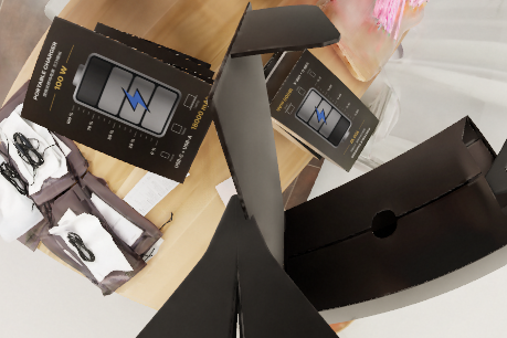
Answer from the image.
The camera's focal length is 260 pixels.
Of the black printed box at pixel (x=138, y=126) and the black box at pixel (x=418, y=238), the one closer to the gripper's fingertips is the black box.
Lining my fingers up with the point at (x=187, y=131) takes a sideways move of 48 millimetres to the left.
The lateral offset of the point at (x=74, y=30) from the gripper fingertips is 144 millimetres to the left.
The horizontal offset in the image from the tool tip to the point at (x=416, y=196) is 118 millimetres to the right.
The forward distance from the fingertips along the gripper's pointing direction to the point at (x=416, y=196) is 33 millimetres.
In the gripper's forward direction, the gap from the tips to the point at (x=187, y=131) measures 140 millimetres.
